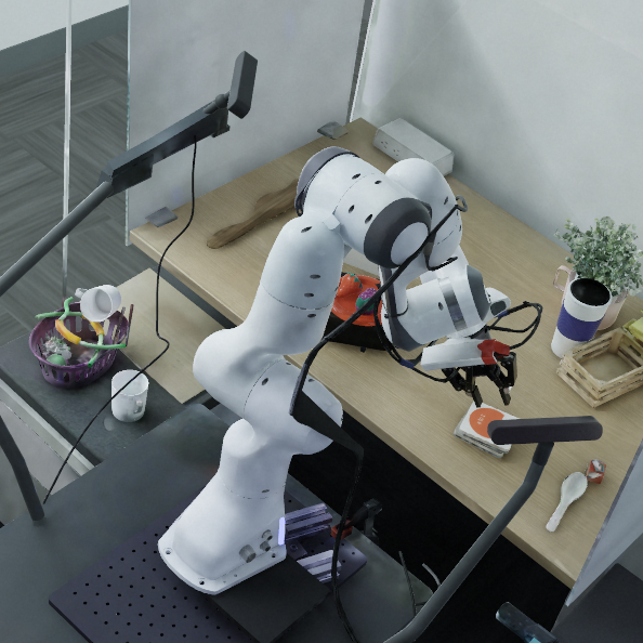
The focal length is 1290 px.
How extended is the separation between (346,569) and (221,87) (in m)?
1.085

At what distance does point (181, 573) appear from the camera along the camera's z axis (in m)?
2.079

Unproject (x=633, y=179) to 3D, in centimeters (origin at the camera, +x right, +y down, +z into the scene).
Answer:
(65.9, -30.0, 271.4)

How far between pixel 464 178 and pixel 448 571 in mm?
960

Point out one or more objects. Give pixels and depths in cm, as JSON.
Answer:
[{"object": "wooden utensil", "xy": [271, 200], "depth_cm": 283.8}, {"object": "white spoon", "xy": [571, 488], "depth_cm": 235.6}, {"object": "wooden crate", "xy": [607, 375], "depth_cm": 259.4}, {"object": "purple basket", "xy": [87, 365], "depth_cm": 260.0}, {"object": "green potted plant", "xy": [602, 234], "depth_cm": 263.1}, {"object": "white travel cup", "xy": [566, 333], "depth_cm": 256.6}]

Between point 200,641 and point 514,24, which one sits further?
point 514,24

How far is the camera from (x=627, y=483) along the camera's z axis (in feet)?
6.640

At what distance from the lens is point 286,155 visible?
9.822 feet

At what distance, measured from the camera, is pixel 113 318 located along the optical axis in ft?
8.942

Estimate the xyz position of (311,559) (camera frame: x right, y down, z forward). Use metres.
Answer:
(-0.017, 0.400, 2.162)

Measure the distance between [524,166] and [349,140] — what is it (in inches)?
17.16

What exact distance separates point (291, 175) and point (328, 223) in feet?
3.823

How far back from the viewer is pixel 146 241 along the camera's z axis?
2.696 metres

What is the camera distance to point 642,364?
8.519ft

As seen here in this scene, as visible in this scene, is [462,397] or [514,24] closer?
[462,397]

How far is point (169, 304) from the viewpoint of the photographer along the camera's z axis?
2.884 m

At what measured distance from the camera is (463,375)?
254.0 cm
